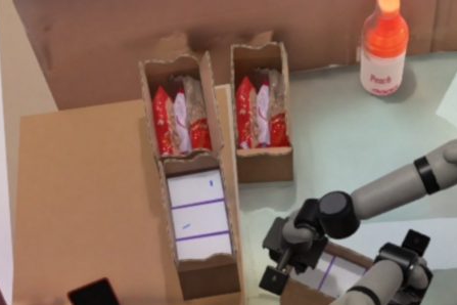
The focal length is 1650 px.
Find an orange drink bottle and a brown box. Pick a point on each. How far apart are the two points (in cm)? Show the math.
Orange drink bottle: pixel (387, 73), depth ≈ 318.2 cm
Brown box: pixel (268, 55), depth ≈ 313.8 cm
Gap in the image plane ≈ 23.1 cm
Depth gap = 318.2 − 313.8 = 4.4 cm
Total distance = √(gap in the image plane² + depth gap²) = √(23.1² + 4.4²) = 23.5 cm
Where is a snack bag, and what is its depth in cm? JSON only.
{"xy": [163, 102], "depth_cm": 307.6}
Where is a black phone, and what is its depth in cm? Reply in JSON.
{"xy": [89, 303], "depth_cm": 305.7}
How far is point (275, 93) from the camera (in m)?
3.14
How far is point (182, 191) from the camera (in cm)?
300.6
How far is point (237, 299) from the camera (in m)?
3.06
